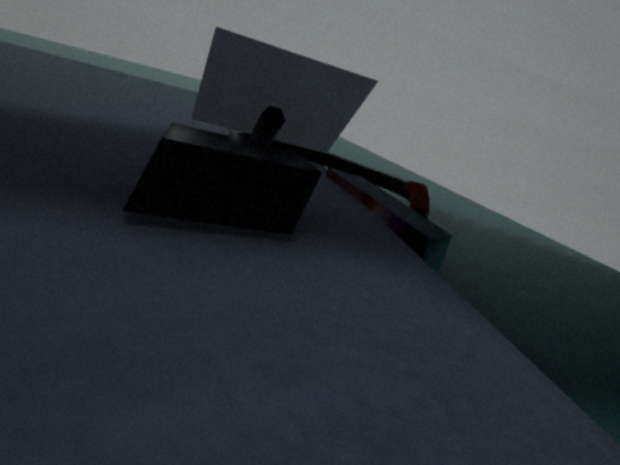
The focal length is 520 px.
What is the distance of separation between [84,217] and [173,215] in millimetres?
13

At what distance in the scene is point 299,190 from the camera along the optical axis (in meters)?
0.091

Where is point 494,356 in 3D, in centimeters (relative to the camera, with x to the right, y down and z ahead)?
(2.5, 1.7, 7.0)

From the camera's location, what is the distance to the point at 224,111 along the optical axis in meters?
0.120

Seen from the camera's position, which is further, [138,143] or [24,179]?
[138,143]

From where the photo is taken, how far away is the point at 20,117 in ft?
0.425

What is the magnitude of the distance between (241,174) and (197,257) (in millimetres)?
17

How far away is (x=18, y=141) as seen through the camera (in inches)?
4.26

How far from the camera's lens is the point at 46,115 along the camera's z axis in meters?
0.138

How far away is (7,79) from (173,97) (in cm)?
8.5

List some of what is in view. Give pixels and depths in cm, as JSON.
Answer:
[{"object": "small black box", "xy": [267, 194], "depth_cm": 8.9}]

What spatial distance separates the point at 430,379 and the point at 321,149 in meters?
0.083

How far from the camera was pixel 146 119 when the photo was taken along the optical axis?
0.174 metres

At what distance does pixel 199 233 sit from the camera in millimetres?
86

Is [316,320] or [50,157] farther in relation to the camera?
[50,157]

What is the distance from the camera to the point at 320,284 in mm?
78

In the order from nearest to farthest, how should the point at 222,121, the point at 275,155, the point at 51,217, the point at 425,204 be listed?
1. the point at 51,217
2. the point at 275,155
3. the point at 222,121
4. the point at 425,204

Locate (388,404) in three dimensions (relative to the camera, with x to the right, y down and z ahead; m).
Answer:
(0.008, 0.018, 0.053)
